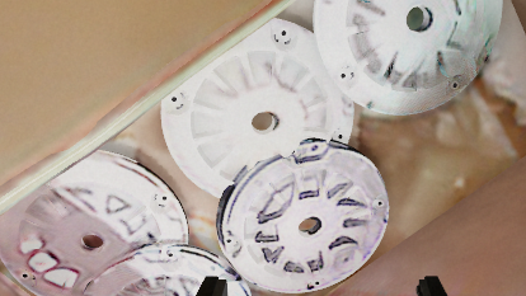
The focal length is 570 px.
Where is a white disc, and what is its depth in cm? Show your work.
Pixel: (272, 208)
Edges: (223, 253), (384, 183)
Size in pixels = sqrt((384 - 223)**2 + (253 - 183)**2) = 176 px
Actual size ~ 13.9 cm
Depth = focal length * actual size / size in pixels = 570 * 13.9 / 176 = 45.0 cm
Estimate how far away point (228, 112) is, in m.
0.395
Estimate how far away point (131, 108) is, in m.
0.191
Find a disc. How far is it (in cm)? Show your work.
Pixel: (43, 245)
Edges: (16, 279), (166, 182)
Size in pixels = sqrt((166 - 16)**2 + (279 - 182)**2) = 179 px
Actual size ~ 14.1 cm
Depth = focal length * actual size / size in pixels = 570 * 14.1 / 179 = 44.9 cm
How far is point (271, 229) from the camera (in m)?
0.438
